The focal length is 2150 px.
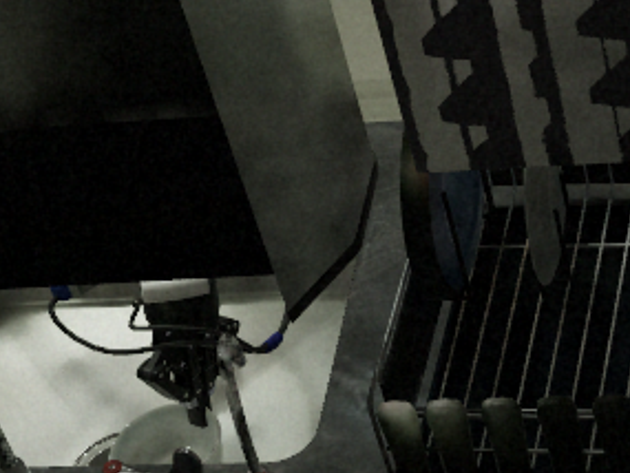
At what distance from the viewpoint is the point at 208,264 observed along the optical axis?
1643 mm

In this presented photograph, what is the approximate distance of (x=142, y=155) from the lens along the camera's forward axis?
1760 millimetres

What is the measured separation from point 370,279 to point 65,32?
0.515 metres

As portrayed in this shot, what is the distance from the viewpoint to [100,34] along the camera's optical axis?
1.740 meters

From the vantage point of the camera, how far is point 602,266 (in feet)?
6.792

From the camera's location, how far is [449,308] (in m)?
2.084

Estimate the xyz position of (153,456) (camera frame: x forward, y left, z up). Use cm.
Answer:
(220.4, 16.5, -22.5)

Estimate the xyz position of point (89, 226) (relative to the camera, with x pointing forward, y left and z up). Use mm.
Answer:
(1710, 178, 8)

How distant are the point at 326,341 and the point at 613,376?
428 millimetres

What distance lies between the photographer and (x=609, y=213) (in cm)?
203.8

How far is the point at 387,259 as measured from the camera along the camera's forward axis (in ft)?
7.070

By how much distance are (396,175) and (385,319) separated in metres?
0.211

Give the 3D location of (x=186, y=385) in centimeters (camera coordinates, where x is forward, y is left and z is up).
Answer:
(215.3, 12.8, -14.9)

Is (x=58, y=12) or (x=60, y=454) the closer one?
(x=58, y=12)

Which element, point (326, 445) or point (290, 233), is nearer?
point (290, 233)

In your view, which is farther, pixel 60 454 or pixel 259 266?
pixel 60 454

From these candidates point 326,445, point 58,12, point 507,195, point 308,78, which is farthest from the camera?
point 507,195

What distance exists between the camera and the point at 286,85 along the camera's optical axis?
1.563 meters

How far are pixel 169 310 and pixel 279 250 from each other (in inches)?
19.37

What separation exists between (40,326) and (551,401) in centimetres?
85.3

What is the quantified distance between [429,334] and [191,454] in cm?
25.0

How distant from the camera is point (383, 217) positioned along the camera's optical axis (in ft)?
7.228

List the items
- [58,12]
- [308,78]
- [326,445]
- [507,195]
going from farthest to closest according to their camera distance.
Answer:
[507,195] → [326,445] → [58,12] → [308,78]
